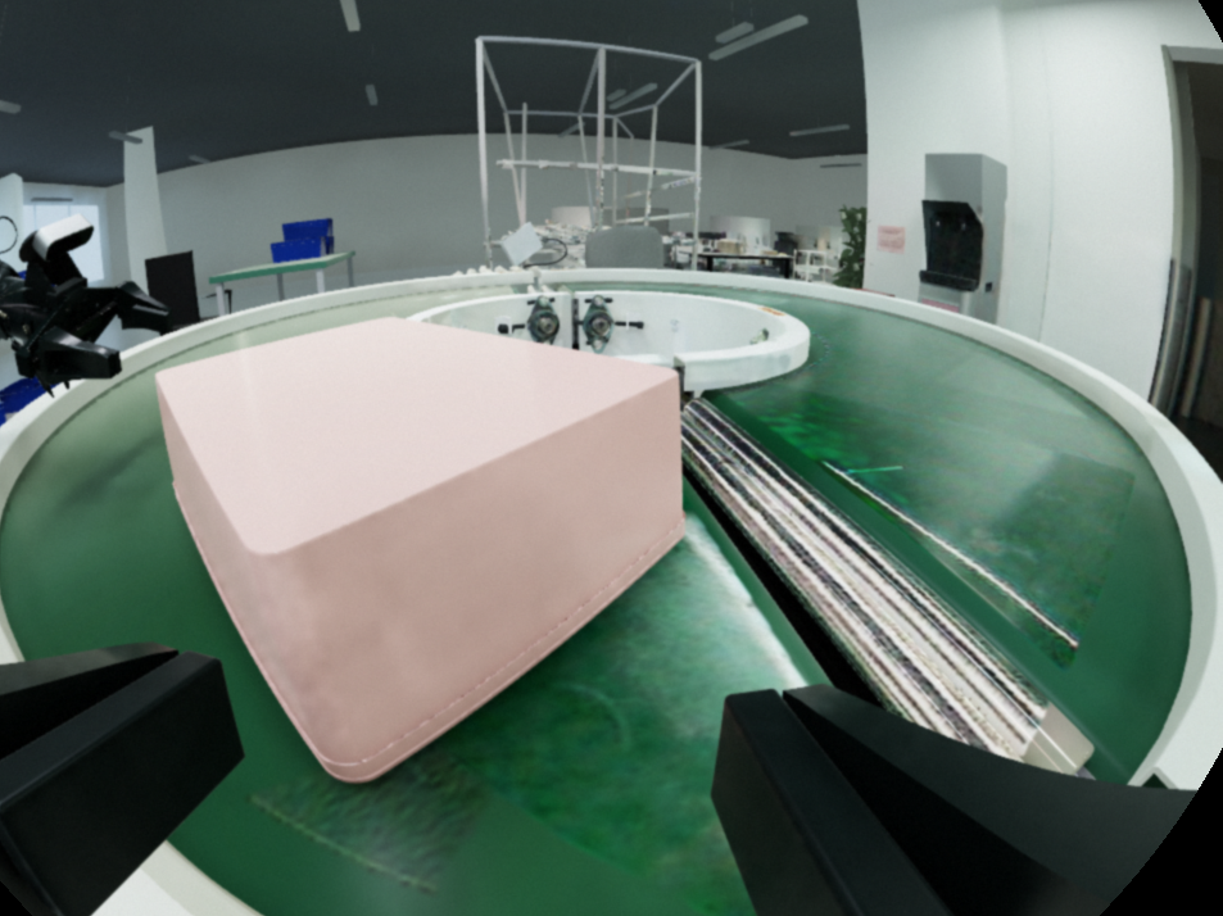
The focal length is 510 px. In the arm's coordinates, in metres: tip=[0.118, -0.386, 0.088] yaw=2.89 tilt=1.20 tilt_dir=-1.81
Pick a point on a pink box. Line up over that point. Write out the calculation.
Pink box: at (558, 471)
Going straight down, the gripper lands at: (520, 900)
Error right in the image: about 0.012 m
Error up in the image: about 0.128 m
Image right, in the arm's axes = (cos(yaw), sin(yaw)) = (cos(2.89), sin(2.89)) = (-0.969, 0.249)
Image up, in the arm's axes = (-sin(yaw), cos(yaw)) = (-0.249, -0.969)
Move = error right * image right + error up * image up = 0.012 * (-0.969, 0.249) + 0.128 * (-0.249, -0.969) = (-0.043, -0.121) m
Target = tip + move = (0.118, -0.386) + (-0.043, -0.121) = (0.075, -0.507) m
Length of the move = sqrt((-0.043)^2 + (-0.121)^2) = 0.128 m
Lined up to begin with (within 0.02 m)? 0.128 >= 0.02, so no
